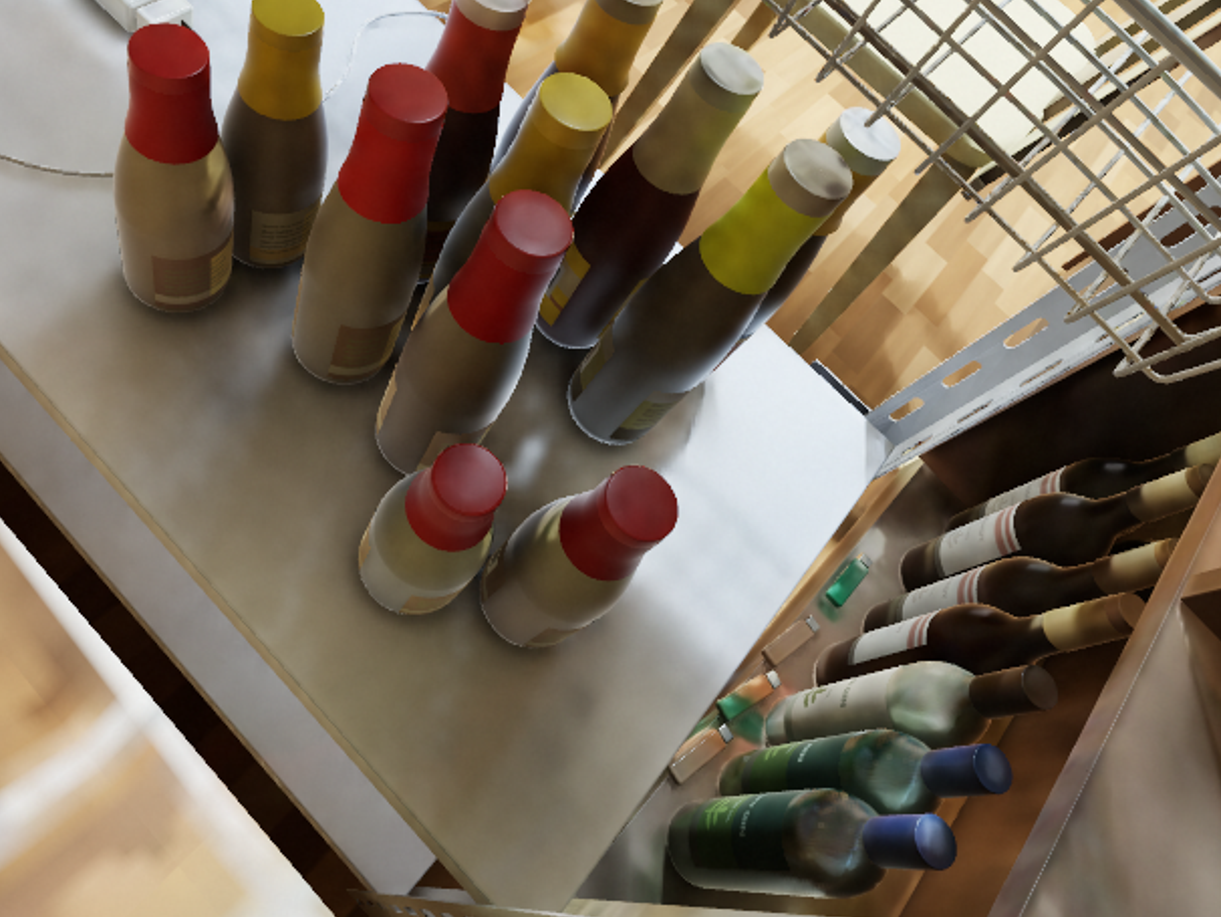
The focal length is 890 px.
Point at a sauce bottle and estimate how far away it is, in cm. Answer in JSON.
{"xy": [343, 345], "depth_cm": 46.4}
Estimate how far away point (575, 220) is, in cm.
49.8
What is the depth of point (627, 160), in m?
0.45
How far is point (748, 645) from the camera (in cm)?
50.5
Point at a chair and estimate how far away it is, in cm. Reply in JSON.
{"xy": [883, 242], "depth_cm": 101.2}
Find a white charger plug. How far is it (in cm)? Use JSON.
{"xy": [138, 7], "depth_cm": 57.0}
